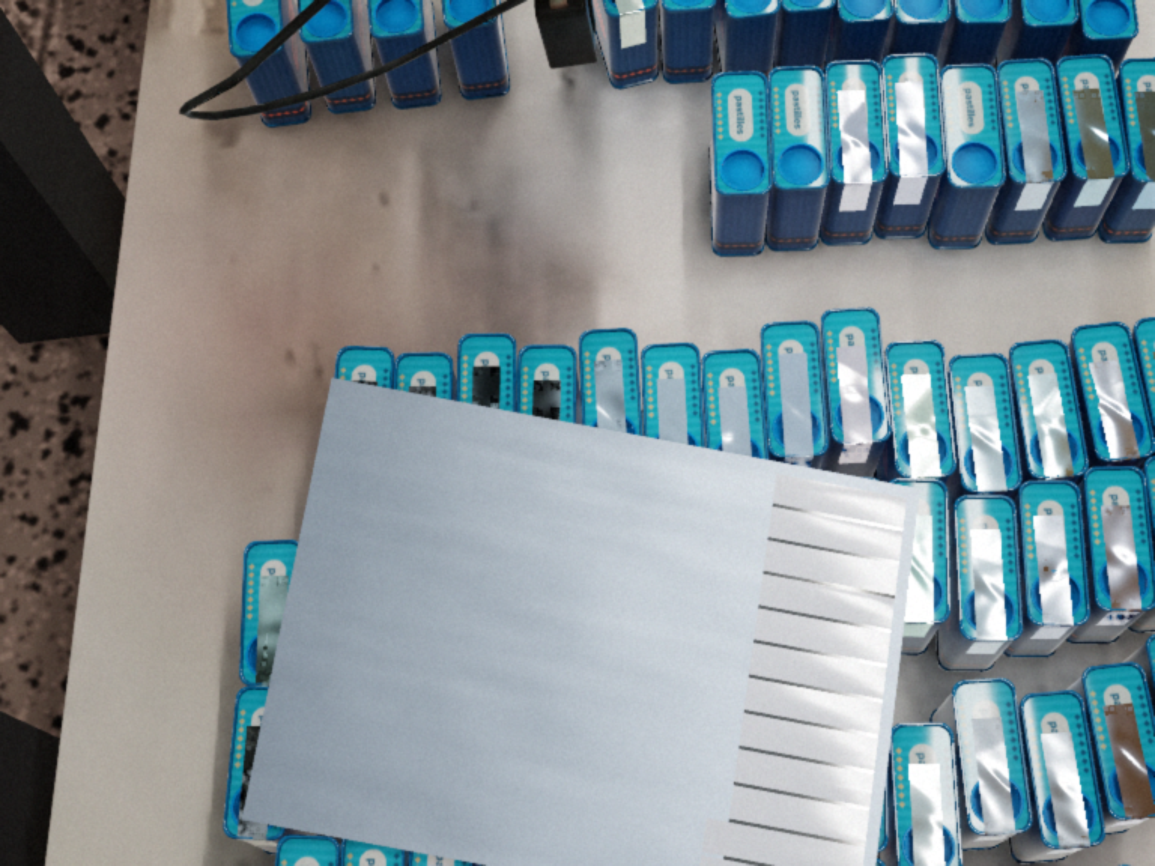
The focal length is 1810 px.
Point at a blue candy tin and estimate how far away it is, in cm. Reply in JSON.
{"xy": [808, 175], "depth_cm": 108.2}
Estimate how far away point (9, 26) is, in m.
1.567
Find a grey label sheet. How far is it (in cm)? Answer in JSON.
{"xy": [671, 600], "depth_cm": 99.5}
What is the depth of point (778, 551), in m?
1.001
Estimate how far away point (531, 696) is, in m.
0.982
